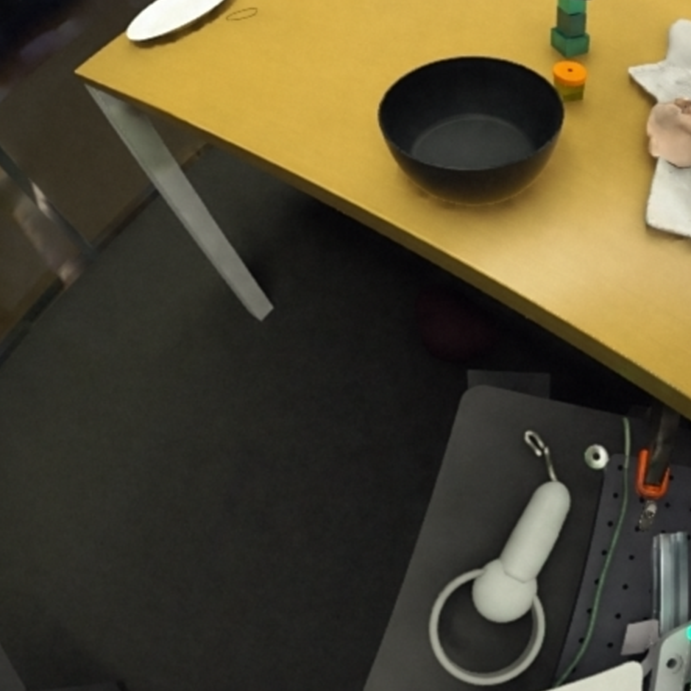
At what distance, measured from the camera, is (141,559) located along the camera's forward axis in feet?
4.603

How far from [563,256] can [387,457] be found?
105.7 cm

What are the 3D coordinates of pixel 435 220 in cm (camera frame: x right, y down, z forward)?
(8.2, -11.3, 44.8)

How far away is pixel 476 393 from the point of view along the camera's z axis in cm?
46.6

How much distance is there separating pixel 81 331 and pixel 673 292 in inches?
79.12

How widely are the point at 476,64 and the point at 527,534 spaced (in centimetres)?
44.1

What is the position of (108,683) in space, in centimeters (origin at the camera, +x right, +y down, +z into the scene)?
(-69.1, 99.2, 115.1)

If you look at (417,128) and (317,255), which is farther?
(317,255)

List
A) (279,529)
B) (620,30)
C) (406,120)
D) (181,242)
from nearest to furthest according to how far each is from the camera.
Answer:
(406,120), (620,30), (279,529), (181,242)

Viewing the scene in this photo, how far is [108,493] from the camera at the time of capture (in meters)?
1.526

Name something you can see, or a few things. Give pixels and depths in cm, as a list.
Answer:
- cloth (677, 145): 39.9 cm
- black bowl (517, 116): 46.6 cm
- controller (515, 581): 35.1 cm

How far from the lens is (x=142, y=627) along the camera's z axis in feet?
4.274

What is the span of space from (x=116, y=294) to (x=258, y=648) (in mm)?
1412

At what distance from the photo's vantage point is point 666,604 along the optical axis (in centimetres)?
30.8

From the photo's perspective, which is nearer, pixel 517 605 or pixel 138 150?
pixel 517 605

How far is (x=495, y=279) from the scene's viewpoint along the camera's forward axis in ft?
1.341

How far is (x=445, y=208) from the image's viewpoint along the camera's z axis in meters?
0.452

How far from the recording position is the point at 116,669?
4.110 ft
